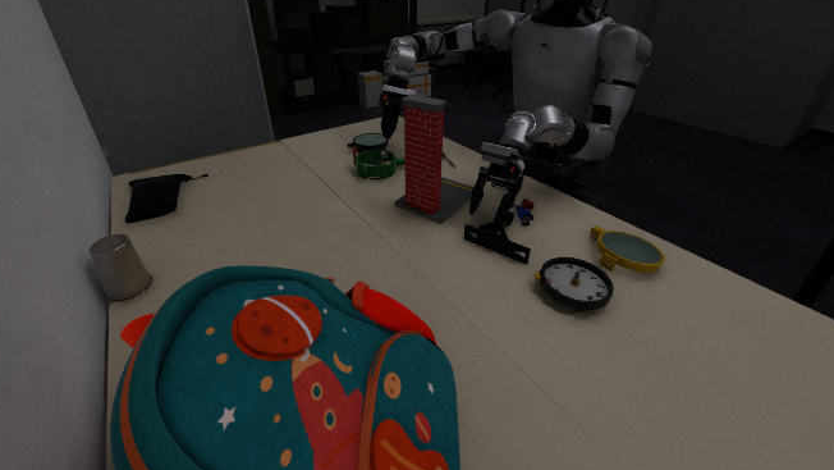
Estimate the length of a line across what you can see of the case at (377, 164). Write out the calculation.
True size ≈ 9.7 cm
Endpoints: (354, 163), (396, 166)
Size in pixels = sqrt((396 - 354)^2 + (166 - 163)^2) = 42 px
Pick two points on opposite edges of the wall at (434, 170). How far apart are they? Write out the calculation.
True size ≈ 22.5 cm
Endpoints: (431, 220), (440, 99)
Size in pixels = sqrt((440 - 431)^2 + (220 - 99)^2) = 121 px
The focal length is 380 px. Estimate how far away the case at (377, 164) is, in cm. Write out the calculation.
Depth = focal length * true size / size in pixels = 380 * 9.7 / 42 = 87.8 cm
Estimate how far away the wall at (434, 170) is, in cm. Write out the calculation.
Depth = focal length * true size / size in pixels = 380 * 22.5 / 121 = 70.7 cm
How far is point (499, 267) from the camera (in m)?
0.602
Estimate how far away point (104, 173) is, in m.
0.866
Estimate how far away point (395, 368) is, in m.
0.335
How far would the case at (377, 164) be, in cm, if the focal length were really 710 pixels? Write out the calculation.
Depth = focal length * true size / size in pixels = 710 * 9.7 / 42 = 164.0 cm
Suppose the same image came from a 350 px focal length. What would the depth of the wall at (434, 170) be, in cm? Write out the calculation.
Depth = focal length * true size / size in pixels = 350 * 22.5 / 121 = 65.1 cm
